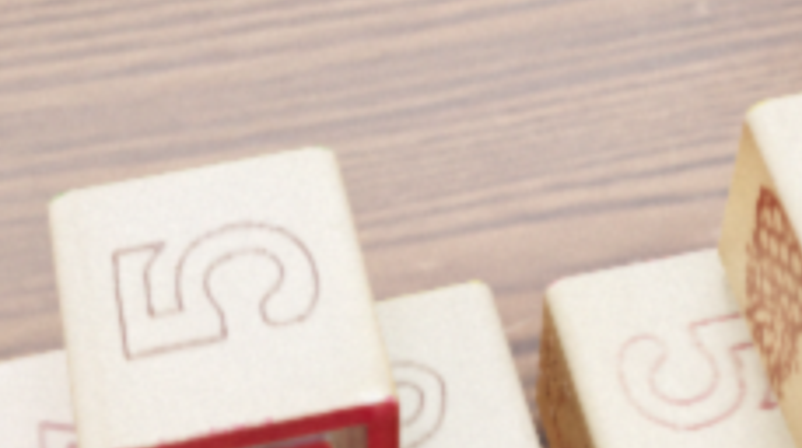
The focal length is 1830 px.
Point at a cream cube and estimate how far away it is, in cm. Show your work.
Pixel: (243, 306)
Edge pixels: (70, 396), (384, 338)
Apparent size = √((384 − 70)² + (396 − 338)²) = 319 px
Actual size ≈ 3.0 cm
Depth = focal length × actual size ÷ apparent size = 1830 × 3.0 ÷ 319 = 17.2 cm
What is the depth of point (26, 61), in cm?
27.5
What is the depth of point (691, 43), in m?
0.273
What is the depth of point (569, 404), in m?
0.210
